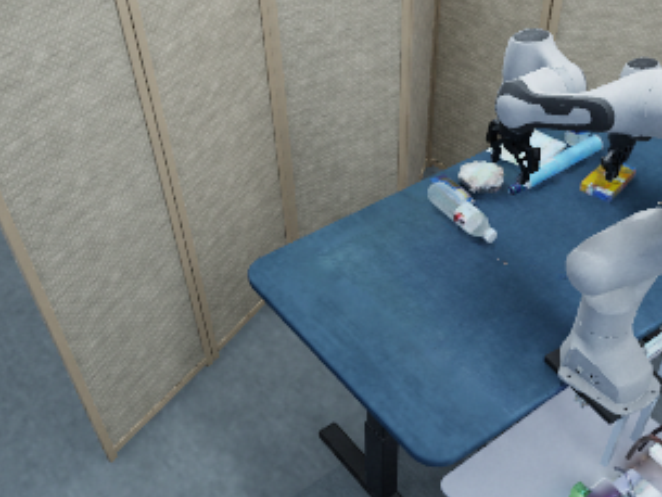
depth to the light blue tube near (580, 153) ... 2.23 metres
closest between the clear plastic bottle near (443, 198) and the spot at (513, 137) ... the spot at (513, 137)
lens-to-spot at (439, 98) distance ... 3.20 metres
the spot at (307, 213) depth estimate ... 2.83 metres
Euclidean the spot at (68, 248)–the spot at (200, 268) ... 0.56 metres
the light blue tube near (580, 153) → the clear plastic bottle near (443, 198) length ... 0.45 metres
